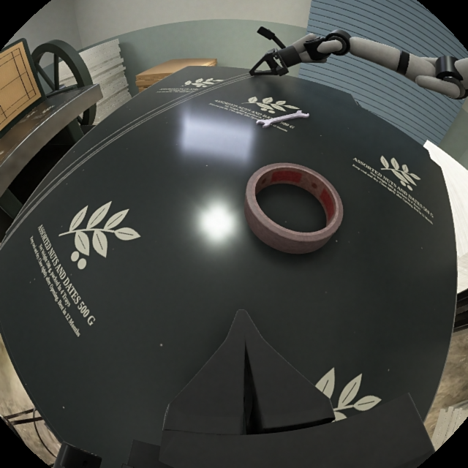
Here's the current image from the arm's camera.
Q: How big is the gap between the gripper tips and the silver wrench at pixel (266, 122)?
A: 0.285 meters
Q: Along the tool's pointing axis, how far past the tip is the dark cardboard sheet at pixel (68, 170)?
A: 0.172 meters
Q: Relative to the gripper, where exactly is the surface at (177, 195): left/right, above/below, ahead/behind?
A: Left: 0.064 meters, up: 0.045 meters and forward: 0.121 meters
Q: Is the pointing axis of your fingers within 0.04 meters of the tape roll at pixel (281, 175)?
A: No
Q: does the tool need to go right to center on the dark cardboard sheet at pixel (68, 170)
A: No
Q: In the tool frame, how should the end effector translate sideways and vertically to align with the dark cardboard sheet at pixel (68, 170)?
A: Left: 0.265 meters and up: 0.088 meters
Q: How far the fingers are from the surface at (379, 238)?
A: 0.180 meters
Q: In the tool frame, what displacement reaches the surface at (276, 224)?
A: Right: 0.029 meters, up: 0.032 meters and forward: 0.068 meters
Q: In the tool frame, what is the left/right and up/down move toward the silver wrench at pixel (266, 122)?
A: Right: 0.046 meters and up: 0.139 meters
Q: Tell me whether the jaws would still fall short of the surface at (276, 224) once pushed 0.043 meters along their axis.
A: Yes
